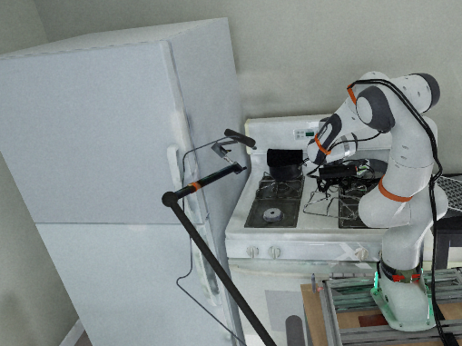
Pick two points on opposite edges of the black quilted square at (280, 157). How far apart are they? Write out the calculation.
Physical size ≈ 17.6 cm
Edges: (266, 157), (302, 157)
Size in the image = 302 - 266 = 36 px
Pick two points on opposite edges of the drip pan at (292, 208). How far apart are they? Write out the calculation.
Physical size ≈ 22.3 cm
Edges: (248, 213), (298, 213)
Size in the image = 298 - 248 = 50 px
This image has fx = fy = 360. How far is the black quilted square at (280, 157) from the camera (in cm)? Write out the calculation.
Depth = focal length * physical size / size in the image = 360 * 17.6 / 36 = 176.0 cm
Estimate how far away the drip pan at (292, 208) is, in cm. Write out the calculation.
Depth = focal length * physical size / size in the image = 360 * 22.3 / 50 = 160.6 cm
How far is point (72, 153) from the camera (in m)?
1.335
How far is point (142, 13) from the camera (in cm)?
195.6
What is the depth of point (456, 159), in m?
2.000
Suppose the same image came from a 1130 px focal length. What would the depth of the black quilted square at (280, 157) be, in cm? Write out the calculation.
Depth = focal length * physical size / size in the image = 1130 * 17.6 / 36 = 552.4 cm
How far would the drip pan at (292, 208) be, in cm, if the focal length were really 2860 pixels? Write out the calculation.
Depth = focal length * physical size / size in the image = 2860 * 22.3 / 50 = 1275.6 cm
